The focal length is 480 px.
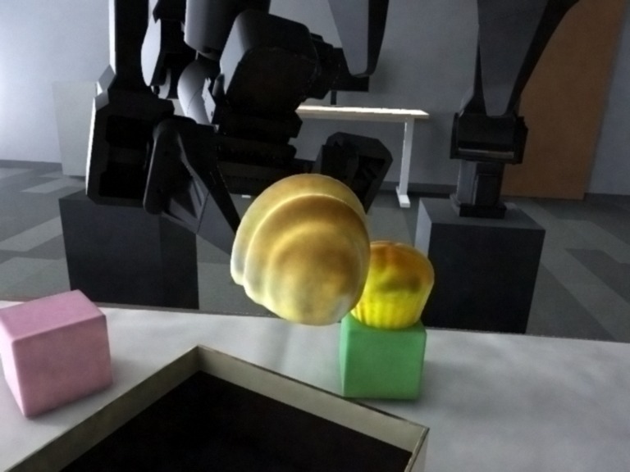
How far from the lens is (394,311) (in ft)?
1.14

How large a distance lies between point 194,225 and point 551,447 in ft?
0.93

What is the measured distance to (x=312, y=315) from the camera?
19.2 cm

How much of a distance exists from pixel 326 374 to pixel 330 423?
0.12 meters

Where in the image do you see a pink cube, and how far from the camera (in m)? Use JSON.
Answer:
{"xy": [57, 368], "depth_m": 0.342}

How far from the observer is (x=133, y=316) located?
1.588 ft

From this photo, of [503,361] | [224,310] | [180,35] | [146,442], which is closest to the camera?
[146,442]

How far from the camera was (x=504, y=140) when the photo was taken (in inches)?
22.65

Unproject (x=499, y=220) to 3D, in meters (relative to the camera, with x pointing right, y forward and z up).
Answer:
(0.244, 0.628, 0.021)

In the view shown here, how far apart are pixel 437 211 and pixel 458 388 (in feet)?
1.03

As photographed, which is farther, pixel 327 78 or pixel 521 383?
pixel 521 383

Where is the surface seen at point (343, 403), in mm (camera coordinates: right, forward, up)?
(16, 270, -95)

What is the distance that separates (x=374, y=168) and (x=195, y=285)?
550 mm

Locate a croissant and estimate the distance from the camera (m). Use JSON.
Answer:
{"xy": [307, 270], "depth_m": 0.188}

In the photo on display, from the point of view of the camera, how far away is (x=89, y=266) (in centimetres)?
67.4

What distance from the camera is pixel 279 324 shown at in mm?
477

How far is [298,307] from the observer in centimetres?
19.1

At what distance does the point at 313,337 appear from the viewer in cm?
45.9

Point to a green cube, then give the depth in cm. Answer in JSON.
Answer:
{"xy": [386, 362], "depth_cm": 36.1}

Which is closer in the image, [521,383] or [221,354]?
[221,354]
